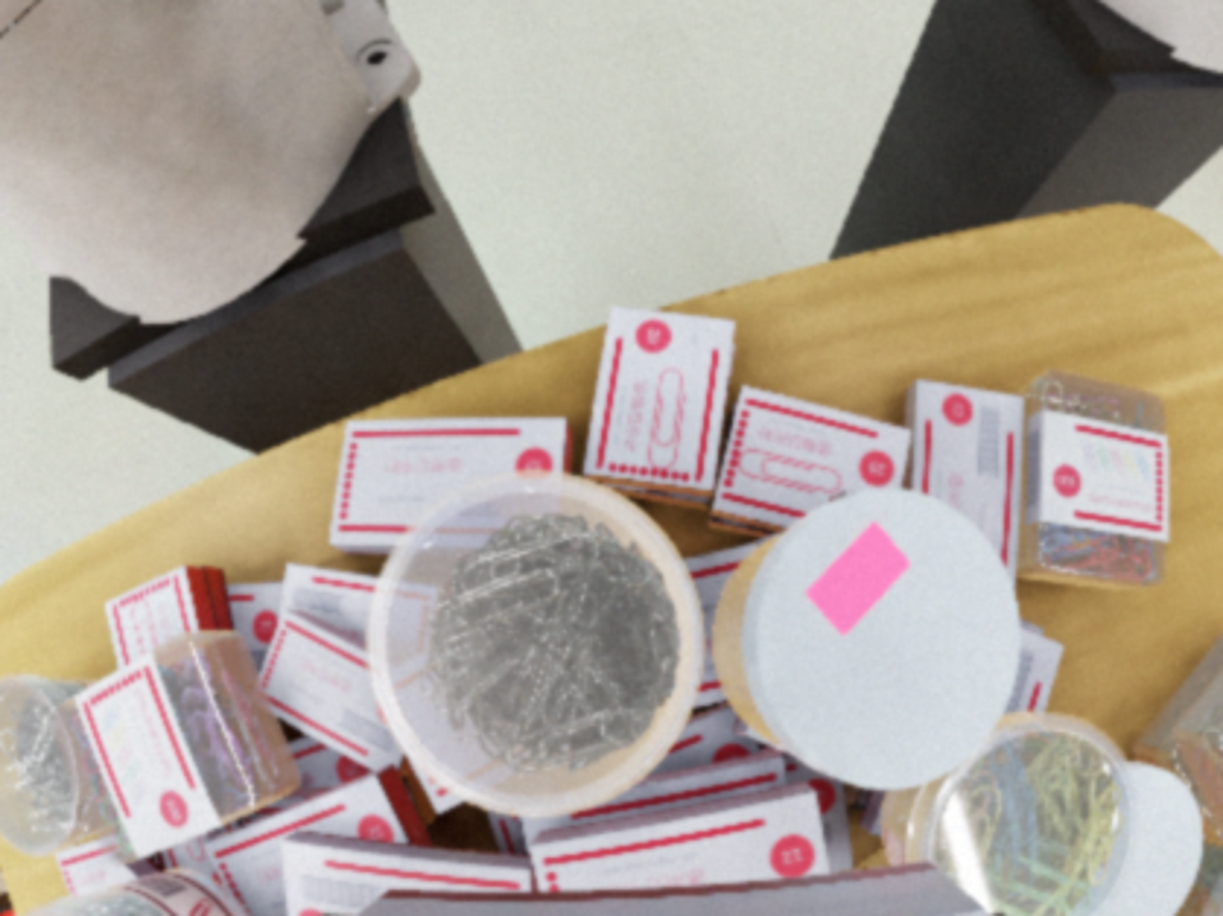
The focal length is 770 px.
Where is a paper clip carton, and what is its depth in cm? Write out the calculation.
Pixel: (646, 439)
Edges: (596, 392), (723, 409)
Apparent size = sqrt((723 - 596)**2 + (409 - 392)**2) = 128 px
Physical size ~ 3.7 cm
Distance = focal length * physical size / apparent size = 770 * 3.7 / 128 = 22.3 cm
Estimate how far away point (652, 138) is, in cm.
122.4
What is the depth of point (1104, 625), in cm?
24.2
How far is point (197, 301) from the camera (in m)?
0.233
